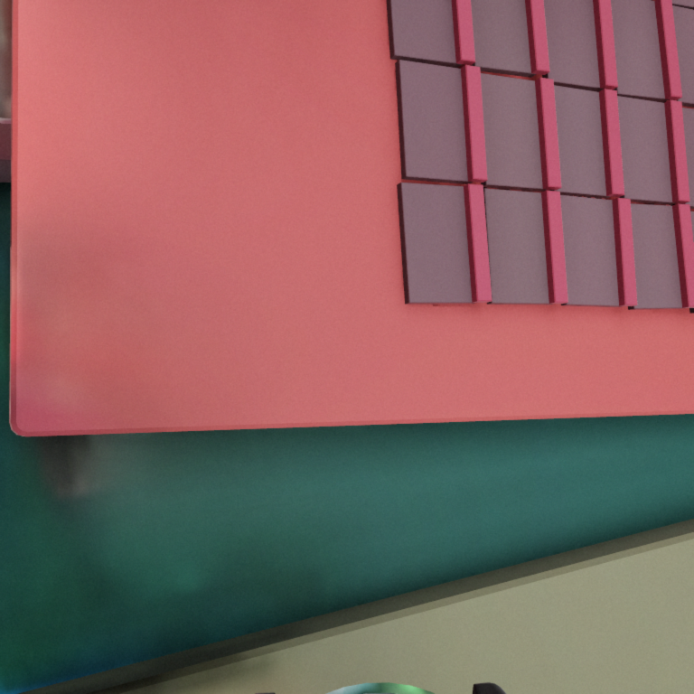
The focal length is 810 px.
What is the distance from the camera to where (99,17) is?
0.573 feet

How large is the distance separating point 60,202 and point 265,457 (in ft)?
0.280

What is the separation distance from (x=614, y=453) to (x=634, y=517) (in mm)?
21

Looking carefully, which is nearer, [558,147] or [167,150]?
[167,150]

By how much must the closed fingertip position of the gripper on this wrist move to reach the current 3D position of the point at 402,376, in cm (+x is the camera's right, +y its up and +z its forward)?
(1.0, 4.1, 9.3)

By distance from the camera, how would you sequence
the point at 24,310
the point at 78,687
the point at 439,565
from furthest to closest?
1. the point at 439,565
2. the point at 78,687
3. the point at 24,310

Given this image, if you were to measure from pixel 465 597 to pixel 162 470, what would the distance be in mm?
86

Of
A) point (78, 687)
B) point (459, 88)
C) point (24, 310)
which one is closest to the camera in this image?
point (24, 310)

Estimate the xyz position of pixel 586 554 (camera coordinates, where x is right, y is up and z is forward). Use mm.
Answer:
(69, -60, 235)

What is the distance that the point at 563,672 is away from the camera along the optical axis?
0.722ft

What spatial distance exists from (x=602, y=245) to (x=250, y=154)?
10.0 cm

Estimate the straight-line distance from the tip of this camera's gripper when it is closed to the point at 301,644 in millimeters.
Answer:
99

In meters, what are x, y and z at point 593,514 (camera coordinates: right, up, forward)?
(0.075, -0.051, 0.248)

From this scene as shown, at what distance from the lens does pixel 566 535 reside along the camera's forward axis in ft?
0.801

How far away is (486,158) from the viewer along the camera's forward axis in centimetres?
20.9

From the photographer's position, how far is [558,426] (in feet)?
0.810

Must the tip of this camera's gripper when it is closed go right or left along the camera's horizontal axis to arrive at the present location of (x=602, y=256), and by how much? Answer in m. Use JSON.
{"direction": "right", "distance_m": 0.066}

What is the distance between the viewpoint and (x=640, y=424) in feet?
0.842

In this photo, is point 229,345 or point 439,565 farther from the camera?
point 439,565

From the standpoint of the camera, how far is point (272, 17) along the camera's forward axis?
0.627 feet

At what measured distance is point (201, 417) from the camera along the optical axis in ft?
0.574

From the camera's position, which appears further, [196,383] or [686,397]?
[686,397]

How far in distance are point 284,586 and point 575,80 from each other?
158mm

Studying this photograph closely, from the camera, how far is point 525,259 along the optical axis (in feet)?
0.691

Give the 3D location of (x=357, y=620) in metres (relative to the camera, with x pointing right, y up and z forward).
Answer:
(0.003, -0.069, 0.205)

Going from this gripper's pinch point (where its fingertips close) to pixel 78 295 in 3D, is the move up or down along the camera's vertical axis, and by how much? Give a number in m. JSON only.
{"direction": "up", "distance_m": 0.059}

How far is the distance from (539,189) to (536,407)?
0.058 metres
